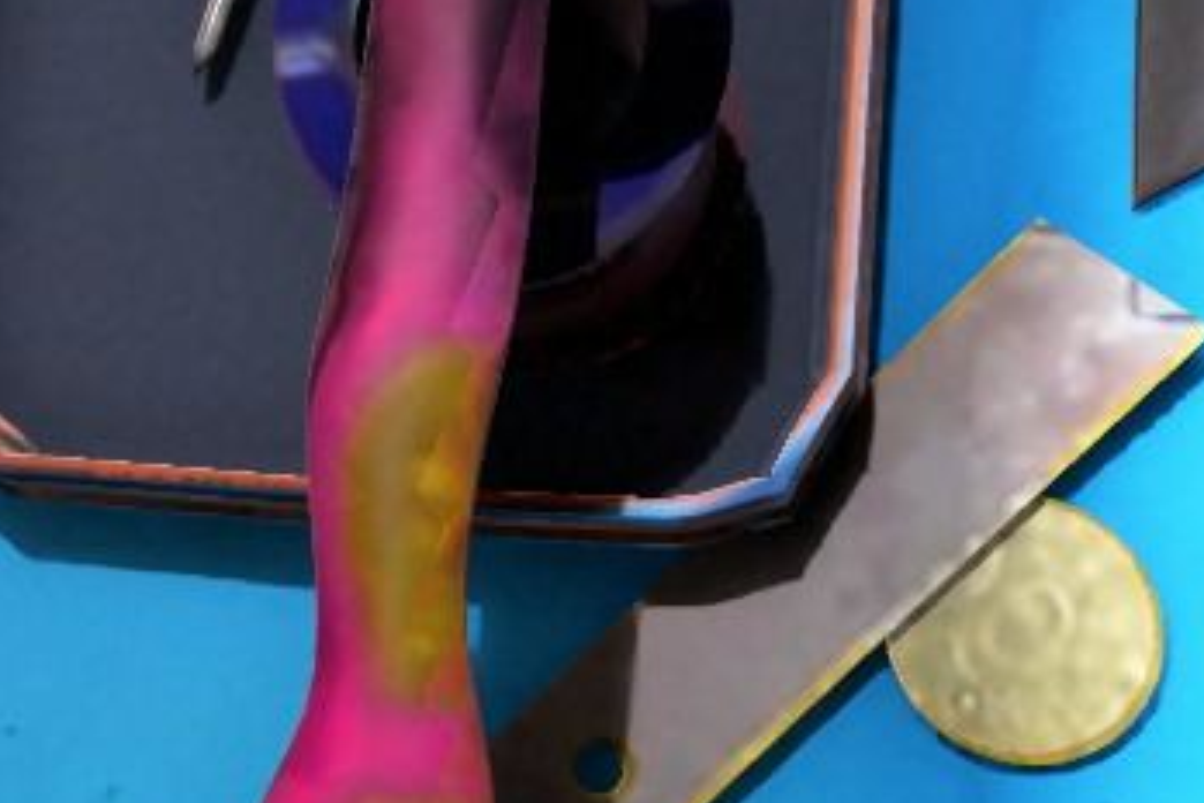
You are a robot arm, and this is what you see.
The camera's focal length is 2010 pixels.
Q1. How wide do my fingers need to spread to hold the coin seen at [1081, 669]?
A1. roughly 23 mm

